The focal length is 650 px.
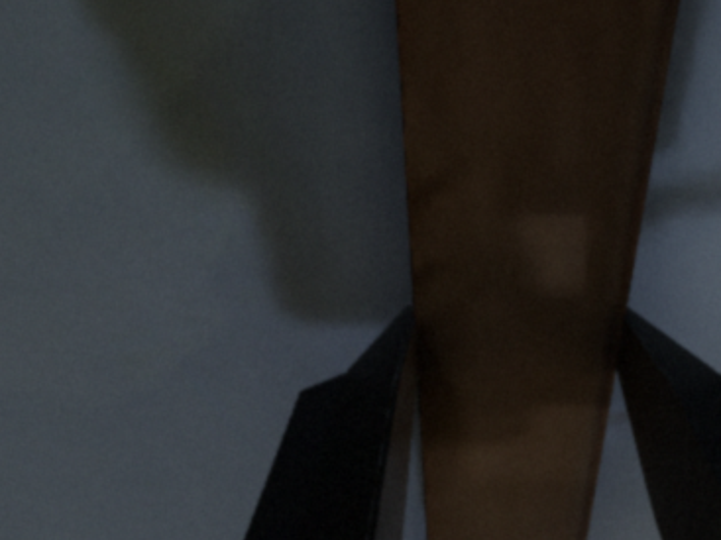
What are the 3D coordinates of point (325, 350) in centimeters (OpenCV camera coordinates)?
(-0.7, 1.8, 14.5)

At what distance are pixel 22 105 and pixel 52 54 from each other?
0.012 m

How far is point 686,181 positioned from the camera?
0.111m

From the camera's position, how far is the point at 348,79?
0.363 feet

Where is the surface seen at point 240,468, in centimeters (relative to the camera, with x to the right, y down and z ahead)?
(-2.9, 5.0, 17.1)

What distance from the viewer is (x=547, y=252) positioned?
3.68 inches

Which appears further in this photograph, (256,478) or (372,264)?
(256,478)

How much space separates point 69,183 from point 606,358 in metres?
0.102

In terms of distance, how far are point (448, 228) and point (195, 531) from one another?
0.135m

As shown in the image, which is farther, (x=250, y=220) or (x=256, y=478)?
(x=256, y=478)

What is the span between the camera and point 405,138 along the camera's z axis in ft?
0.285

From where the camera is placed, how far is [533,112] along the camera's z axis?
3.23 inches

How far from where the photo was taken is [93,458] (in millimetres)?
175

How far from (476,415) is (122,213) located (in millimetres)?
76

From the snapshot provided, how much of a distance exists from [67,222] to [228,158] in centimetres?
3.6

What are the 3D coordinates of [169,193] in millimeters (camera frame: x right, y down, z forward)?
(-34, -14, 128)

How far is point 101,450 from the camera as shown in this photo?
17.3 cm

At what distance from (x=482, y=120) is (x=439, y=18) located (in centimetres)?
1.4

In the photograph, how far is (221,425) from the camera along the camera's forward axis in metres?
0.163

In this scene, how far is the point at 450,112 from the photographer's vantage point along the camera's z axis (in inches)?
3.30
